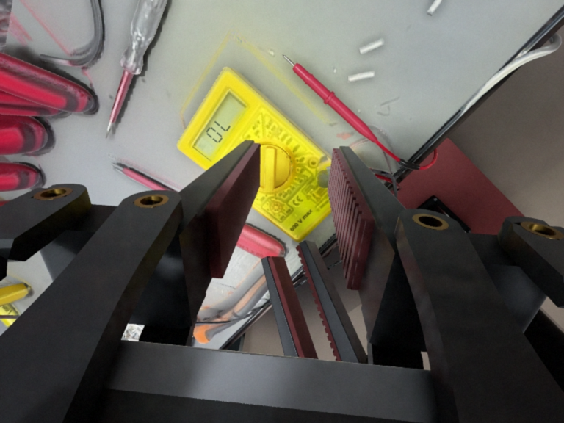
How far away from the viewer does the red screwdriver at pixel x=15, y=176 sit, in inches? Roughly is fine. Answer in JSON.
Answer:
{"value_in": 9}
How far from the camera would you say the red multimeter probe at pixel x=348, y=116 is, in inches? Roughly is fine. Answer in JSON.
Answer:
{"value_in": 8}
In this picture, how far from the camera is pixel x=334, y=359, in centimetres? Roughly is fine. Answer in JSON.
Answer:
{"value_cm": 134}
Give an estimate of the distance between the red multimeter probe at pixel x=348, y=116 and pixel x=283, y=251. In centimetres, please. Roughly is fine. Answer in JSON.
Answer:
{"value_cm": 13}
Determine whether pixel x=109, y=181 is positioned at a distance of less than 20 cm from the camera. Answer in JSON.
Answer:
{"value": false}
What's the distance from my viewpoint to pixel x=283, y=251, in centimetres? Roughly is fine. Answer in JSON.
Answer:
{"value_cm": 25}
